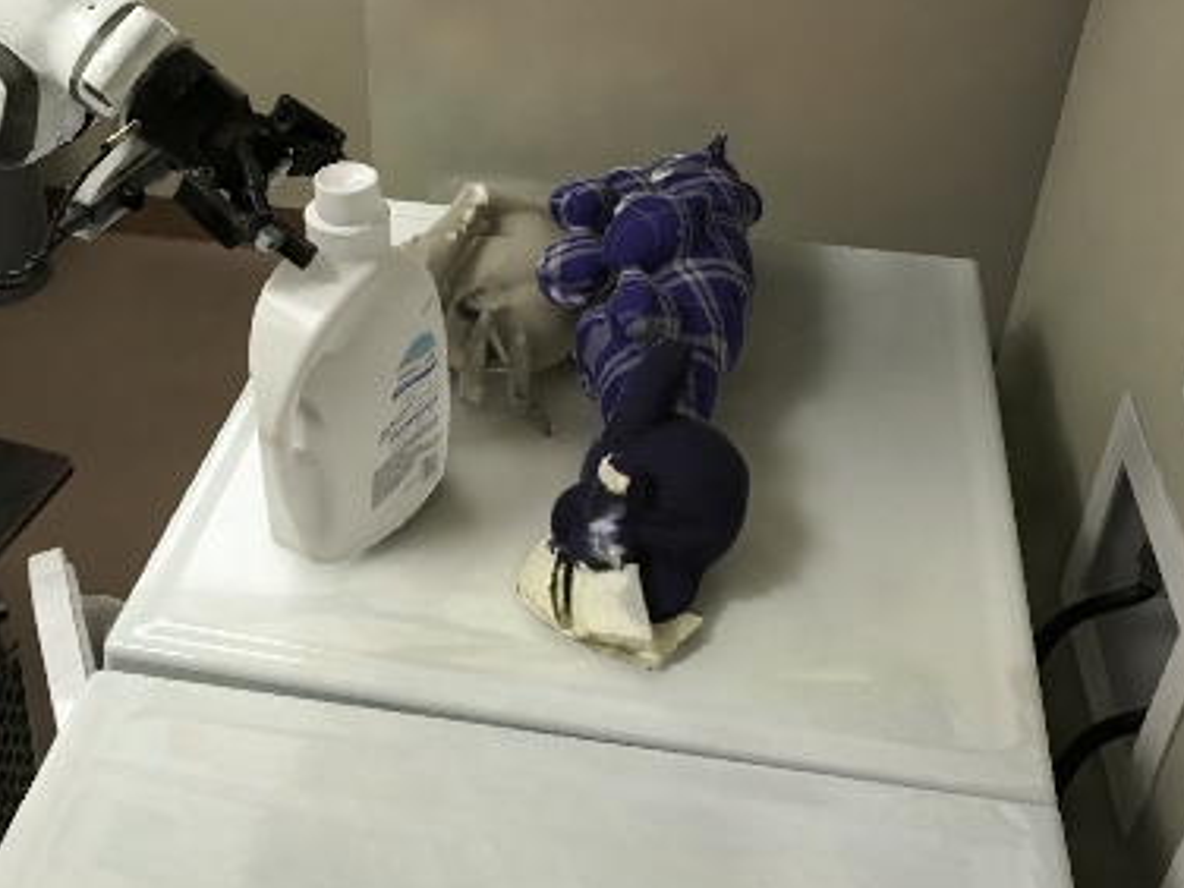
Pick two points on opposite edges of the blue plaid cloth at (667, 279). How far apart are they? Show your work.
Actual size: about 19.1 cm
Edges: (538, 284), (755, 277)
Size in pixels = sqrt((755 - 538)^2 + (284 - 277)^2) = 217 px
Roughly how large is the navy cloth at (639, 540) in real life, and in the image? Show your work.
Actual size: about 19.6 cm
Edges: (585, 646), (704, 418)
Size in pixels = sqrt((704 - 585)^2 + (646 - 418)^2) = 257 px
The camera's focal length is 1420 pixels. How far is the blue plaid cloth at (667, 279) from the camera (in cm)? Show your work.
Depth = focal length * actual size / size in pixels = 1420 * 19.1 / 217 = 125.0 cm
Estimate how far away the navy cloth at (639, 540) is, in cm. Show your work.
Depth = focal length * actual size / size in pixels = 1420 * 19.6 / 257 = 108.3 cm
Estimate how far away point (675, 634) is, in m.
1.029
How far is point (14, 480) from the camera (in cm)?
177.8
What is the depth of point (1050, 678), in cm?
136.1
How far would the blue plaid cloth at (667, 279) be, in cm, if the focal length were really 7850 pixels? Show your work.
Depth = focal length * actual size / size in pixels = 7850 * 19.1 / 217 = 690.9 cm
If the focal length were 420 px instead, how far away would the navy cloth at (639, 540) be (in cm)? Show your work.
Depth = focal length * actual size / size in pixels = 420 * 19.6 / 257 = 32.0 cm
